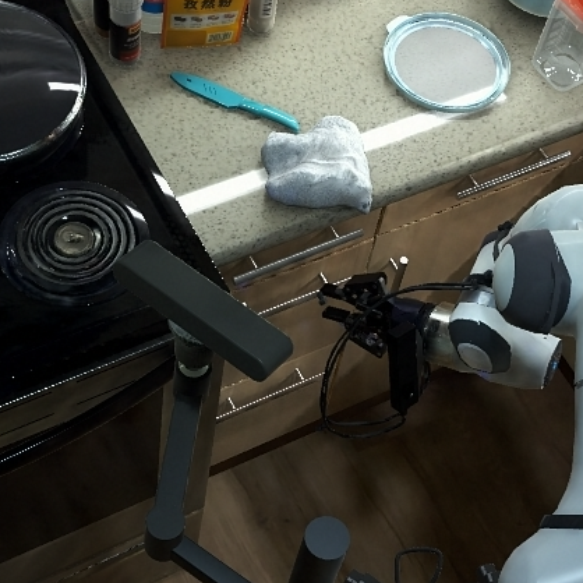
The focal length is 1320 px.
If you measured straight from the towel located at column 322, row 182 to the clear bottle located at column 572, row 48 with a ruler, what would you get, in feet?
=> 1.4
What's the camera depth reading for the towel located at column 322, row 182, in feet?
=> 5.6
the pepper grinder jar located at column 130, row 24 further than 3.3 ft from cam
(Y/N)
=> Y
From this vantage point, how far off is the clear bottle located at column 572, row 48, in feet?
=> 6.1
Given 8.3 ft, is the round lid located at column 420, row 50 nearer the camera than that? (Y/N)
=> Y
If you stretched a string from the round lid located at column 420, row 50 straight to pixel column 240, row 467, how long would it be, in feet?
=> 3.0
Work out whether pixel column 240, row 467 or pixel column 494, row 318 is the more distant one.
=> pixel column 240, row 467
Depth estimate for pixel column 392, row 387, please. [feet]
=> 5.9
